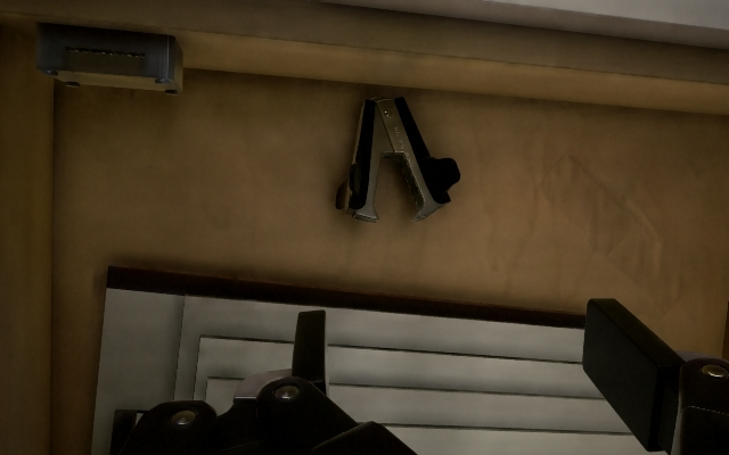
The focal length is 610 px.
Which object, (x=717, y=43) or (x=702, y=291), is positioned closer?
(x=717, y=43)

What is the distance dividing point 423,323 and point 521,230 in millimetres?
69

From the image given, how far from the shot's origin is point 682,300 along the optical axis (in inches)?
12.72

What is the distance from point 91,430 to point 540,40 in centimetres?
24.3

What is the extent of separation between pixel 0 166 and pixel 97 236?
6.8cm

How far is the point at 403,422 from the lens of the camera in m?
0.275

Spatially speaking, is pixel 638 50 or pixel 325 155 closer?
pixel 638 50

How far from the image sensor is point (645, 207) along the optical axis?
0.313 metres

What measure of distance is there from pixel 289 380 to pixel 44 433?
0.192 meters

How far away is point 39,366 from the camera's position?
0.805ft

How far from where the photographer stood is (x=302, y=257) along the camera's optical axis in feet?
0.915

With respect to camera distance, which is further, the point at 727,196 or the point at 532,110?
the point at 727,196

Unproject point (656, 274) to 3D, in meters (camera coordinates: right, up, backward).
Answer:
(0.152, -0.025, -0.318)

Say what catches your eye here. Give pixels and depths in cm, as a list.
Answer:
- staple remover (381,125): 26.6 cm

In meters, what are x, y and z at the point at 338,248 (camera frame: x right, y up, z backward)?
(-0.012, -0.010, -0.282)

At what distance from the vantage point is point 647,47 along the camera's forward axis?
212 mm

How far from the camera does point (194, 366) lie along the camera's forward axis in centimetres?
26.1

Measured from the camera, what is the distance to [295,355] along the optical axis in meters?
0.135
